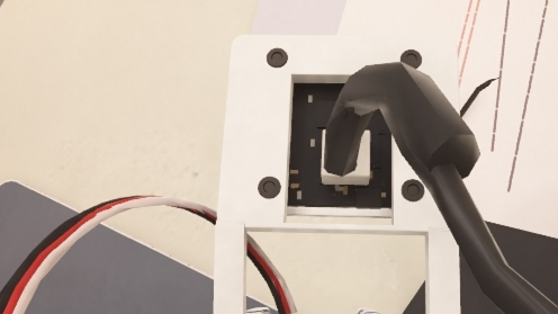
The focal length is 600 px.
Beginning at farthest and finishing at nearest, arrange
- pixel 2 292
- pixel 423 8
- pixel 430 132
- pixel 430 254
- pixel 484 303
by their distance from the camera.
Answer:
pixel 423 8 → pixel 484 303 → pixel 430 254 → pixel 2 292 → pixel 430 132

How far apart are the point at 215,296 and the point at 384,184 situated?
40 millimetres

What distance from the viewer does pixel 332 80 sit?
125 millimetres

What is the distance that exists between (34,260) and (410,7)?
0.979 ft

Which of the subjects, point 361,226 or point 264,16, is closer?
point 361,226

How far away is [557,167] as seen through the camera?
0.302 metres

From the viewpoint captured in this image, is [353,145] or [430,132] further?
[353,145]

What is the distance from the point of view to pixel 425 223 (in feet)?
0.365

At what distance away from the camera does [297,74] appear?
0.124 metres

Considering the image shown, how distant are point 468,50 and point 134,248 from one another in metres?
0.223

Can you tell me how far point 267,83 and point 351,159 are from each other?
3.1cm

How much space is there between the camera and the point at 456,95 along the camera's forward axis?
11.8 cm

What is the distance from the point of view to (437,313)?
0.357 feet

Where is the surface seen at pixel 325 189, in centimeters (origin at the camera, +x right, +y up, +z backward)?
(1.0, -0.7, -12.1)

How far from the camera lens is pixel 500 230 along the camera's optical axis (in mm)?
303

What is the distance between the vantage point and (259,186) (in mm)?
116

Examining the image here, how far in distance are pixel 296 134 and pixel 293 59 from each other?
16 mm

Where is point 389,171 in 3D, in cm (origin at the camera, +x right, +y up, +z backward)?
(2.3, -0.3, -12.1)

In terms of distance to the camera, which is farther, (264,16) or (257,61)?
(264,16)

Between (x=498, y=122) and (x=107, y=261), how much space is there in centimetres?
23.7

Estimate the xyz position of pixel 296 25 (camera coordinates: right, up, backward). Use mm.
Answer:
(11, 80, -364)

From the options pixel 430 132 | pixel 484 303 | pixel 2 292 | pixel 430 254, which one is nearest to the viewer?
pixel 430 132

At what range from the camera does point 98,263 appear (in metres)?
0.358
